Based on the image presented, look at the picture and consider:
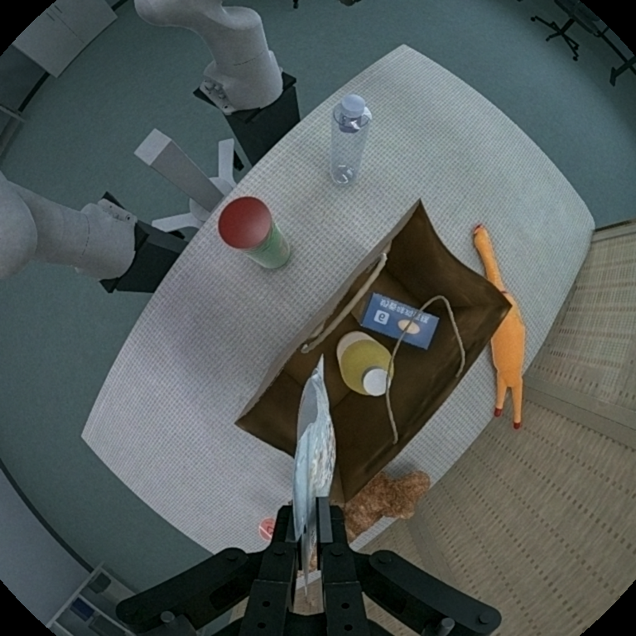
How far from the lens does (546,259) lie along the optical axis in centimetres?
51.3

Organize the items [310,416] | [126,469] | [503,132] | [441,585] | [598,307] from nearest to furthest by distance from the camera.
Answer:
1. [441,585]
2. [310,416]
3. [598,307]
4. [503,132]
5. [126,469]

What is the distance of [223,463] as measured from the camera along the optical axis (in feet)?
1.822

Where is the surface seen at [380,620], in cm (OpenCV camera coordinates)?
(15.7, 76.2, 40.7)

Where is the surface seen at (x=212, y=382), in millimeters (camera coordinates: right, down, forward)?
(-218, 132, 547)

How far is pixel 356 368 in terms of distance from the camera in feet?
1.102

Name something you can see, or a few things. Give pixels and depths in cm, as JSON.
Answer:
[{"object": "clear water bottle", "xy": [343, 147], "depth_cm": 37.2}, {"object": "orange rubber chicken", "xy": [510, 360], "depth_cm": 46.3}, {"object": "snack packet", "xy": [310, 431], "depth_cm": 11.1}]

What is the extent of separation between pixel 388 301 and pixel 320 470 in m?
0.242

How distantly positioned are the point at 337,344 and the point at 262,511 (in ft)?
1.463

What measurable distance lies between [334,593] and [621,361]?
2.092ft

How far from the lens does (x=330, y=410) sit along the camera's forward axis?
1.763ft

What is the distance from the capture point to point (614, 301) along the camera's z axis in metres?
0.381

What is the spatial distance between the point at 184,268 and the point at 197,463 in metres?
0.440

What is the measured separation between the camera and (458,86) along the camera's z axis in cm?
49.9

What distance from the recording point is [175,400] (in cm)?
55.2

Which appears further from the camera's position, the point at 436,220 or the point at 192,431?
the point at 192,431

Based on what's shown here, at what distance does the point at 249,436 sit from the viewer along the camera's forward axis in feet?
1.804

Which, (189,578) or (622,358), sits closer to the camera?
(189,578)
